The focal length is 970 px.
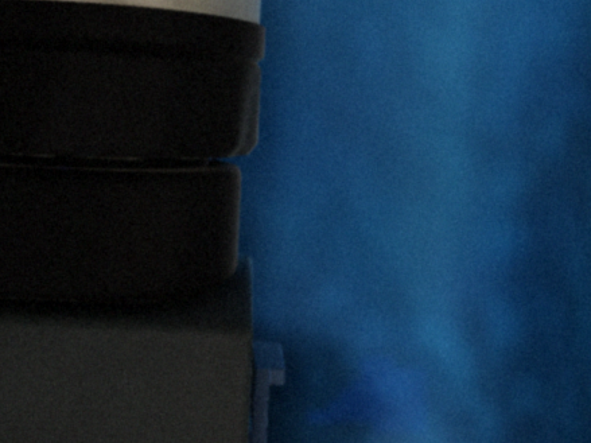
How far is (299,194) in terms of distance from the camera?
10.0 cm

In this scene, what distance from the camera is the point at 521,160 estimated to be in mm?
101

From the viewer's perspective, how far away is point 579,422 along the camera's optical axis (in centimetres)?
10.2

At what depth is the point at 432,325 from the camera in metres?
0.10

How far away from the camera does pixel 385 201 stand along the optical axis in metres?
0.10

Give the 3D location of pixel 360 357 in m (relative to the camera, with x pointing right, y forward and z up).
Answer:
(0.007, 0.101, -0.014)

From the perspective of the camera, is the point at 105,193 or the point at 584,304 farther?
the point at 584,304

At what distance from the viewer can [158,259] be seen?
7.0 centimetres

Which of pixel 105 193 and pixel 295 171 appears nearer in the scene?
pixel 105 193

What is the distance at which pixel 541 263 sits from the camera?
10.2 centimetres

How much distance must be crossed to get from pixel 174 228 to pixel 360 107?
0.116 ft

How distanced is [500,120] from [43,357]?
55mm

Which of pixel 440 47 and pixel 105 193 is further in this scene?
pixel 440 47

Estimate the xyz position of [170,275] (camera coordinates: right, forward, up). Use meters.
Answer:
(-0.009, 0.070, -0.004)

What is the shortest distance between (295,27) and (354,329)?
32 millimetres

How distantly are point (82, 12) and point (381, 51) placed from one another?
42 mm

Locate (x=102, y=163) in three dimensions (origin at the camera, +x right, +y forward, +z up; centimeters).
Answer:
(-1.4, 7.0, 0.4)

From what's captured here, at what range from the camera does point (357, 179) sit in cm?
10.0

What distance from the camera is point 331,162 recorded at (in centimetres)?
10.0

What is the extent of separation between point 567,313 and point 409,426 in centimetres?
2.0
